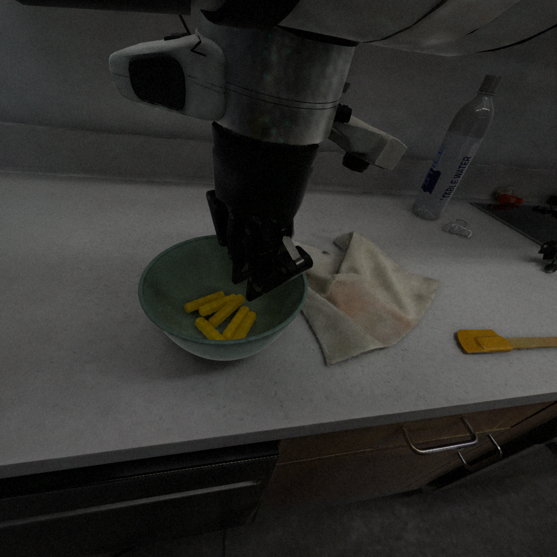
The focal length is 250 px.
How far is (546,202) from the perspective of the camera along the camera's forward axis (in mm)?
868

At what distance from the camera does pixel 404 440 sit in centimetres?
41.9

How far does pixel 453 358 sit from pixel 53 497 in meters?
0.463

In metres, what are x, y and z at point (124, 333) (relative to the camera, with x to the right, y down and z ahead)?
(-0.181, 0.065, 0.299)

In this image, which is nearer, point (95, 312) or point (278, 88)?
point (278, 88)

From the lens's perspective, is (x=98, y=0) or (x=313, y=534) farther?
(x=313, y=534)

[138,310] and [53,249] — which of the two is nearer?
[138,310]

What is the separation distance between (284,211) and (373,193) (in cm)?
67.5

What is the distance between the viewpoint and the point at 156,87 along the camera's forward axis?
0.455 feet

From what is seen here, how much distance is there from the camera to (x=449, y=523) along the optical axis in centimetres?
87.0

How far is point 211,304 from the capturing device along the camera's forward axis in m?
0.308

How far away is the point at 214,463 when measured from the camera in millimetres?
262

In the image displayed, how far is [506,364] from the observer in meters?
0.328

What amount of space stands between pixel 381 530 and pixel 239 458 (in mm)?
938

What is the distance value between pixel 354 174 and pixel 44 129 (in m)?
0.751

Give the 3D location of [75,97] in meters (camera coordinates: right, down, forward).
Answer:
(-0.432, -0.386, 0.543)

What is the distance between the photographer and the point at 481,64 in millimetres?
620

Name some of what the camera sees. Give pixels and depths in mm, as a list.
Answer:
- water bottle (457,138): 544 mm
- kitchen utensil (466,341): 343 mm
- beige cloth (361,285): 393 mm
